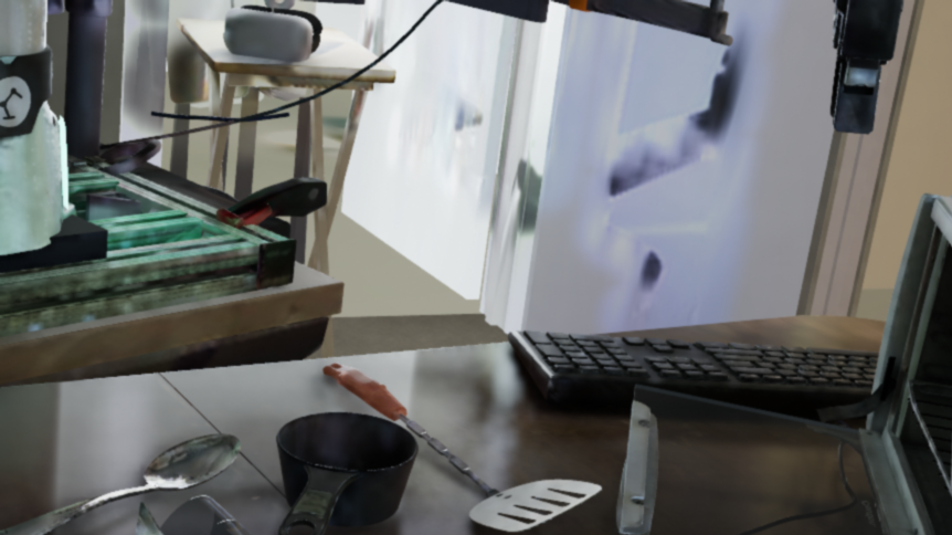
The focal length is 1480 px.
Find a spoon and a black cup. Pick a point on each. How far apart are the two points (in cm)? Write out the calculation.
Spoon: at (168, 473), depth ≈ 88.3 cm
Black cup: at (338, 491), depth ≈ 80.8 cm
Offset in the image plane ≈ 11.3 cm
Depth offset = 88.3 − 80.8 = 7.5 cm
Straight-line distance = √(offset in the image plane² + depth offset²) = √(11.3² + 7.5²) = 13.6 cm
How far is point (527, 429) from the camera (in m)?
1.035
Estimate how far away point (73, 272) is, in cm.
110.8
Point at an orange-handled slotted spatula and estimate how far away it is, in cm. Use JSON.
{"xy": [500, 506], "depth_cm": 88.7}
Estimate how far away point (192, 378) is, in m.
1.034
